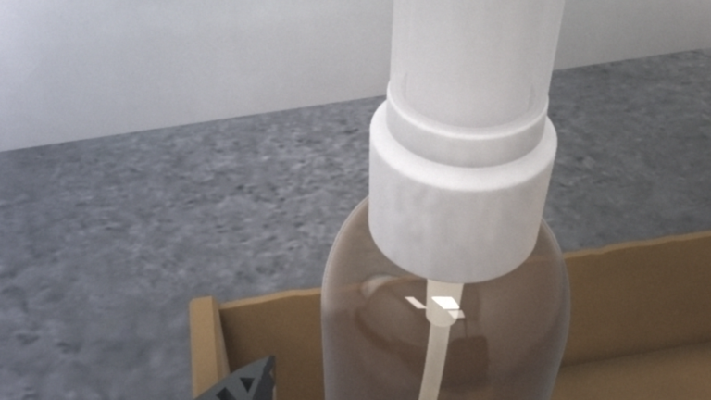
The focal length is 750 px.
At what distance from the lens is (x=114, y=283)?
0.738 feet

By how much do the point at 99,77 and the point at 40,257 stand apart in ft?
0.231

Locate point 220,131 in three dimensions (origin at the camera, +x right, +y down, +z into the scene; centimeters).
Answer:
(-5.1, -2.6, 28.4)

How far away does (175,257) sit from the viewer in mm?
233

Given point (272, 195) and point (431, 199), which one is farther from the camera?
point (272, 195)

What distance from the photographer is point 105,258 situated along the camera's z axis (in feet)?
0.764

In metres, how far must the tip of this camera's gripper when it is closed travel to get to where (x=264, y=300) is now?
0.048

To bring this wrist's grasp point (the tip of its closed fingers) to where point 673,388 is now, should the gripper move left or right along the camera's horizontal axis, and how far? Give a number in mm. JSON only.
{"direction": "right", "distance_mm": 79}

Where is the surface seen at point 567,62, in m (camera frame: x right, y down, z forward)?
(0.090, -0.058, 0.316)

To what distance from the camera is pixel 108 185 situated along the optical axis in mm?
260

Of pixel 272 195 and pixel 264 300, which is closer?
pixel 264 300

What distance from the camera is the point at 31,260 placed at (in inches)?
9.15

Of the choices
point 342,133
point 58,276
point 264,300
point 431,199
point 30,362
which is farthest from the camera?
point 342,133

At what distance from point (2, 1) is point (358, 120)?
0.128 m

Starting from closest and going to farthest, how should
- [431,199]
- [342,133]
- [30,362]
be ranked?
[431,199]
[30,362]
[342,133]

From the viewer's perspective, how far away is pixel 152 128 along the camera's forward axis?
286 mm

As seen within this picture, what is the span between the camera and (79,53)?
25.9cm

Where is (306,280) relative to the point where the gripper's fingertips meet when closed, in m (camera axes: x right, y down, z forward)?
(-0.017, -0.002, 0.109)

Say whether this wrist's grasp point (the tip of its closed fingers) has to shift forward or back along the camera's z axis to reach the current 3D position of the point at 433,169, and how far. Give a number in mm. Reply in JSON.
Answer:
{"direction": "back", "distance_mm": 31}

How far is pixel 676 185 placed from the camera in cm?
25.8

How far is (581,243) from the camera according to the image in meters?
0.237

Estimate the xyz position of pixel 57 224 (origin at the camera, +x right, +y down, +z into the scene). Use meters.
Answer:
(-0.097, 0.008, 0.245)

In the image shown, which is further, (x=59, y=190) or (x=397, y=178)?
(x=59, y=190)

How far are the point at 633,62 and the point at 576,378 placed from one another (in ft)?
0.572

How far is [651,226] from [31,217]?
0.664ft

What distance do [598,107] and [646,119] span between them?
0.018 m
